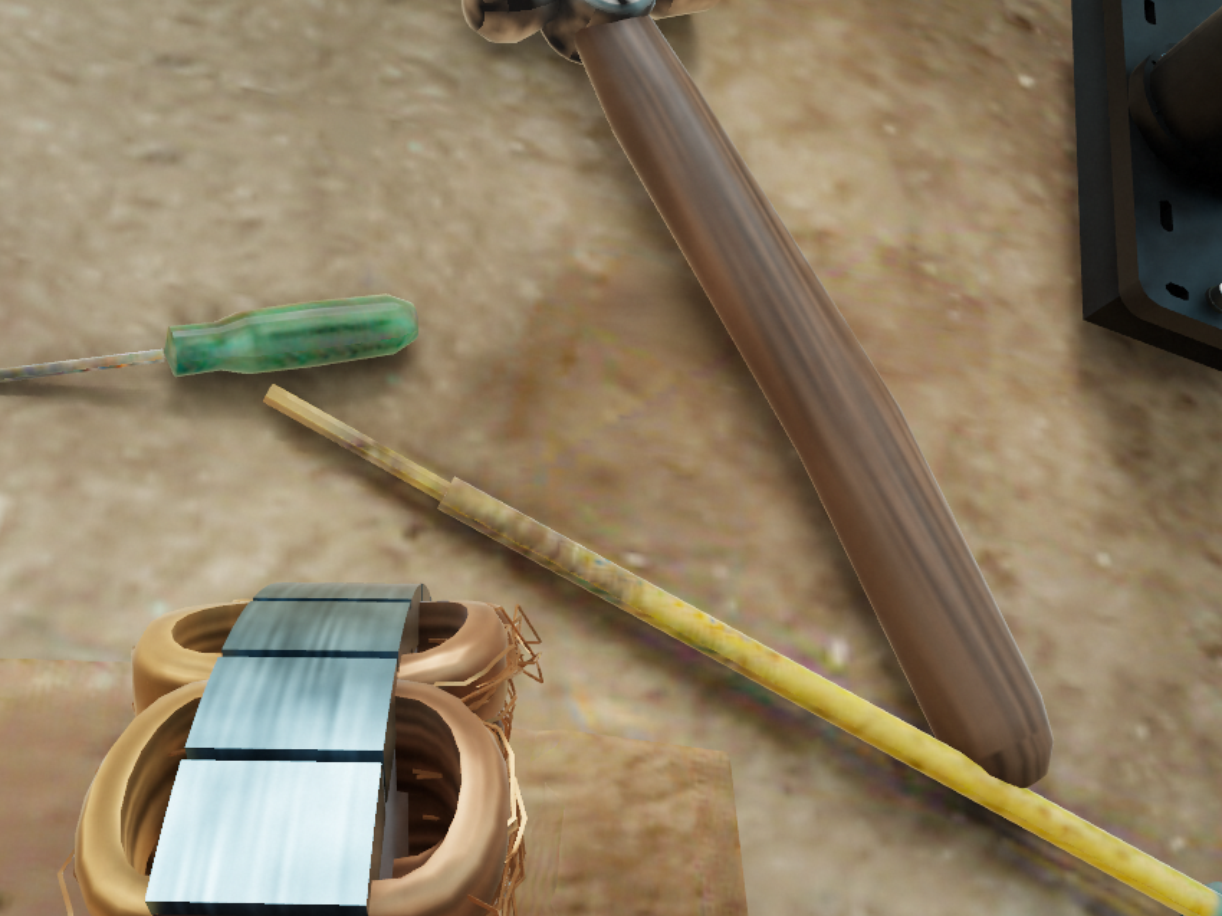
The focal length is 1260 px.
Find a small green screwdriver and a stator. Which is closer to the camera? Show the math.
Small green screwdriver: pixel (344, 337), depth: about 39.6 cm
Stator: pixel (345, 731), depth: about 14.1 cm
Compare the depths: 14.1 < 39.6
Answer: stator
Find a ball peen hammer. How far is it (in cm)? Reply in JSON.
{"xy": [614, 36], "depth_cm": 46.7}
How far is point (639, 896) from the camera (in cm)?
26.6
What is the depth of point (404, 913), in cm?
12.6
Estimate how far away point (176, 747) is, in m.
0.15
